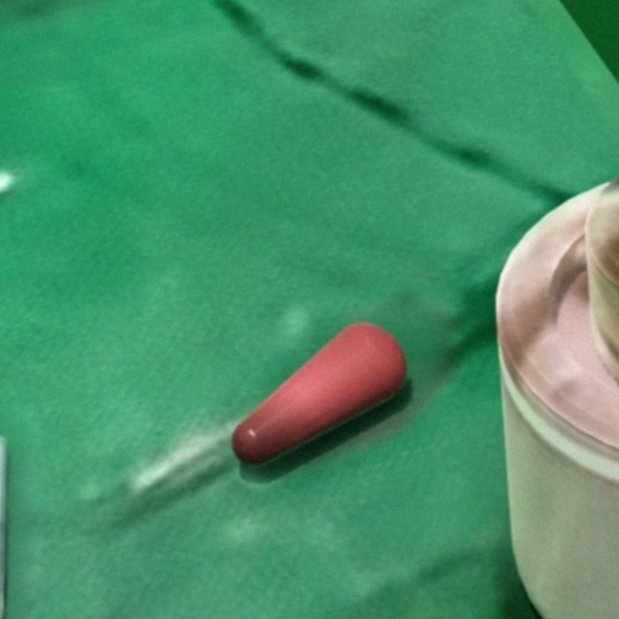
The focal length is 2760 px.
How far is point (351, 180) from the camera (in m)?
0.52
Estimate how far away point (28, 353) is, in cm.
49.2
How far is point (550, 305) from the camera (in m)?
0.41
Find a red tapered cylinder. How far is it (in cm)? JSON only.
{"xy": [346, 378], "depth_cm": 46.2}
